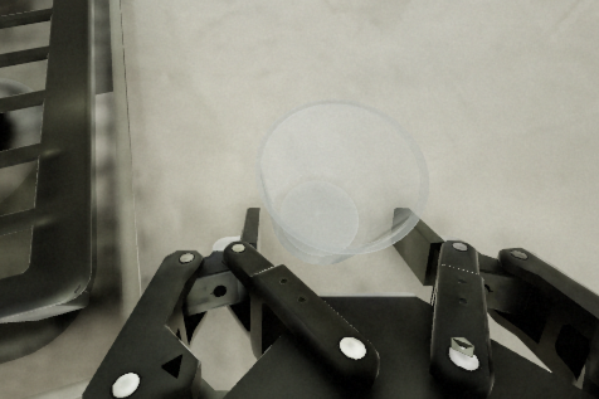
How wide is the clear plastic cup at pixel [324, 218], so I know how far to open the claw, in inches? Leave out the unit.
2.7

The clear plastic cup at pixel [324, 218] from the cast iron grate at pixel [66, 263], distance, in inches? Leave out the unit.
5.0

